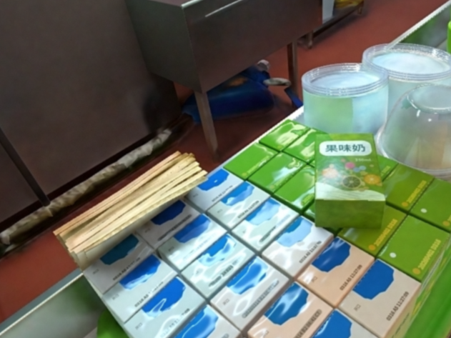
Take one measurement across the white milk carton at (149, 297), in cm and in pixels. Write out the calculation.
Real size ≈ 6.8 cm
Endpoints: (119, 323), (177, 274)
Size in pixels = √((177 - 119)² + (323 - 274)²) = 76 px
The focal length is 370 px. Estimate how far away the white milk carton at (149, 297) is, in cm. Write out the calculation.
Depth = focal length · real size / size in pixels = 370 · 6.8 / 76 = 33.1 cm
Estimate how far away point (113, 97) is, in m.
1.650
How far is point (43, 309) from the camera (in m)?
0.389
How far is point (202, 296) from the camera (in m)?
0.347
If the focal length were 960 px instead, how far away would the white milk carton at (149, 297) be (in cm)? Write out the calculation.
Depth = focal length · real size / size in pixels = 960 · 6.8 / 76 = 85.9 cm
